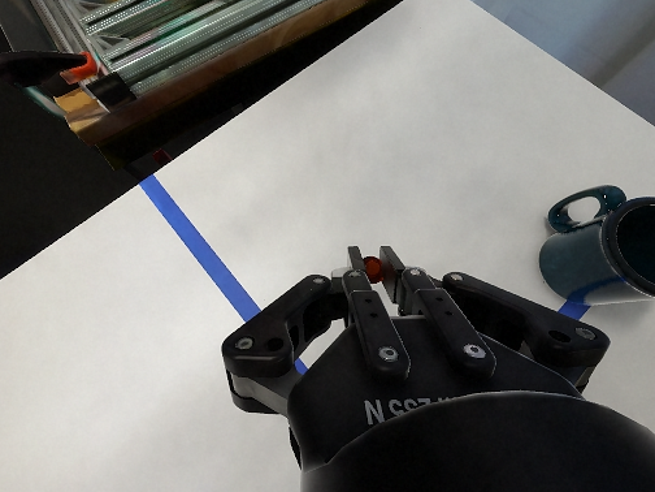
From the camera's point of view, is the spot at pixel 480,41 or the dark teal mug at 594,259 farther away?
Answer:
the spot at pixel 480,41
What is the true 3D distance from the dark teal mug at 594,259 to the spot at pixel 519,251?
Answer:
0.080 meters
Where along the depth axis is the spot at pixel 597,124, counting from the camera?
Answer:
0.397 meters
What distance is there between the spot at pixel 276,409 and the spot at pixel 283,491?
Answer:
0.276 meters
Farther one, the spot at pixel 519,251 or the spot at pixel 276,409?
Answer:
the spot at pixel 519,251
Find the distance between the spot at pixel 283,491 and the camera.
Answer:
0.257 meters
